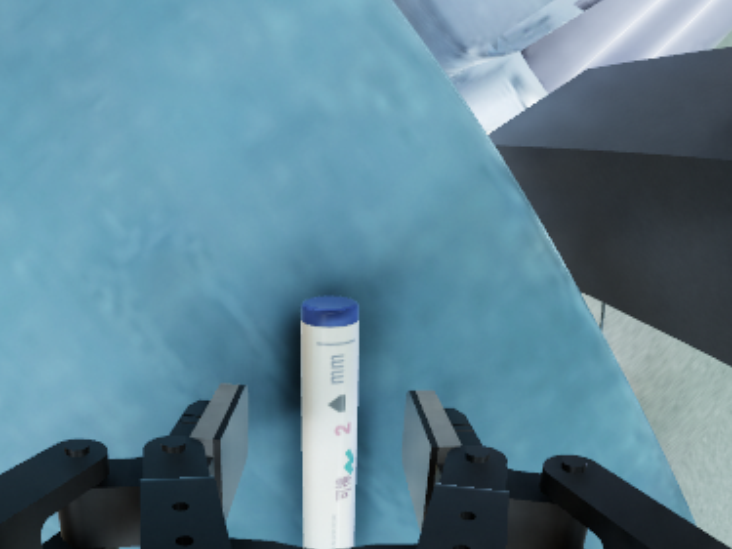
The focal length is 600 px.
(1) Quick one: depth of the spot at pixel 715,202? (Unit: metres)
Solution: 0.244
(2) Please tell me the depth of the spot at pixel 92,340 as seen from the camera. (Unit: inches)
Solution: 6.1
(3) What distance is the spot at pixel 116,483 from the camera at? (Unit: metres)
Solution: 0.101
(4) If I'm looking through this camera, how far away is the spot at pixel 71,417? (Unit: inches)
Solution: 6.3
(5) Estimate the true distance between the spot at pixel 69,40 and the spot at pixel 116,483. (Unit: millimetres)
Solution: 113
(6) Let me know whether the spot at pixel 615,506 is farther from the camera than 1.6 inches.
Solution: yes
